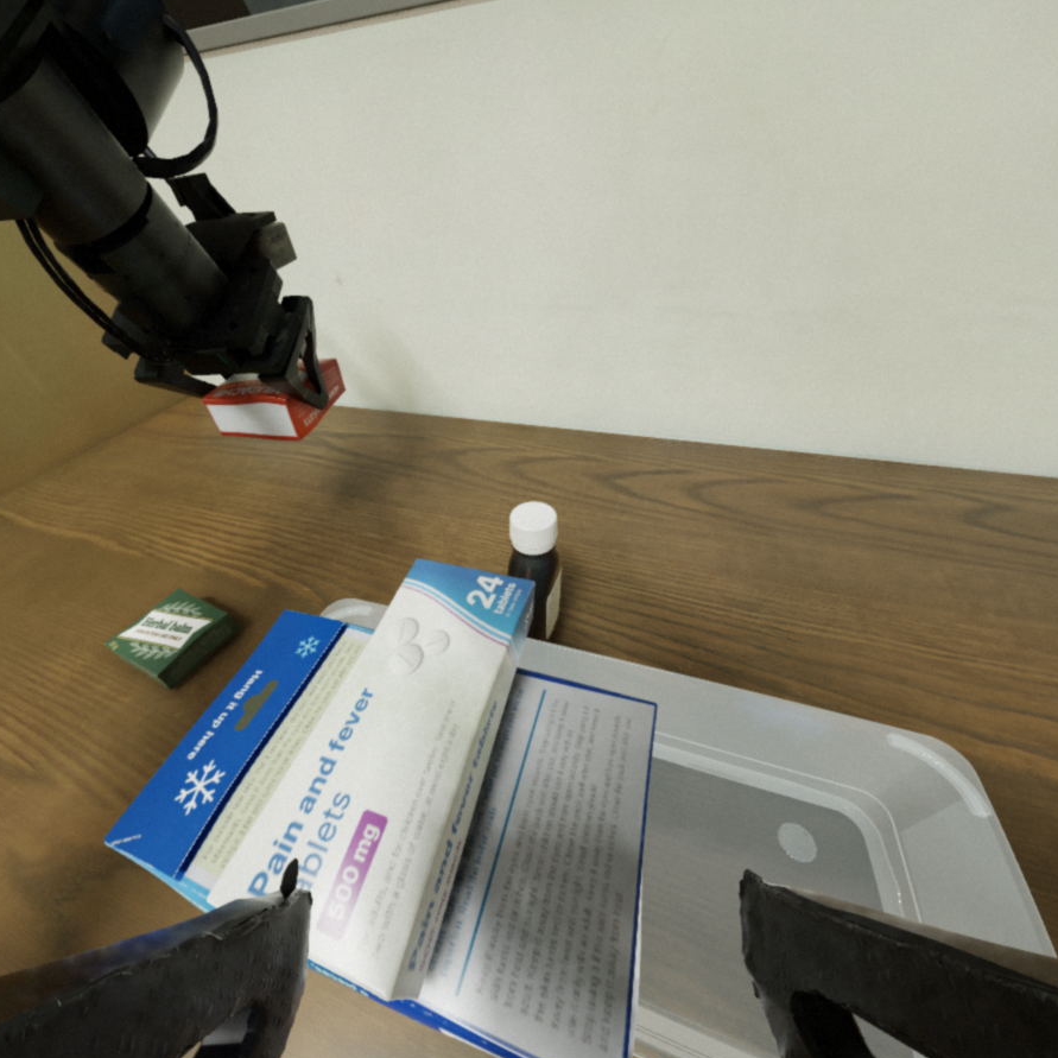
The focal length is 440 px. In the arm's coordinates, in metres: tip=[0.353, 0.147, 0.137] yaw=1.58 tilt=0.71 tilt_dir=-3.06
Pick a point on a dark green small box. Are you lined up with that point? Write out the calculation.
Dark green small box: pixel (165, 641)
Going straight down, the gripper lands at: (533, 963)
Offset right in the picture ~ -0.264 m
Offset up in the picture ~ 0.184 m
Picture right, in the arm's axes = (cos(yaw), sin(yaw)) = (cos(1.58), sin(1.58)) = (-0.009, 1.000)
Picture up, in the arm's axes = (-sin(yaw), cos(yaw)) = (-1.000, -0.009)
Move = offset right * picture right + offset up * picture up = -0.264 * (-0.009, 1.000) + 0.184 * (-1.000, -0.009) = (-0.182, -0.266) m
Target = tip + move = (0.353, 0.147) + (-0.182, -0.266) = (0.171, -0.119) m
Distance to move = sqrt((-0.182)**2 + (-0.266)**2) = 0.322 m
Lined up (within 0.02 m)? 0.322 >= 0.02, so no
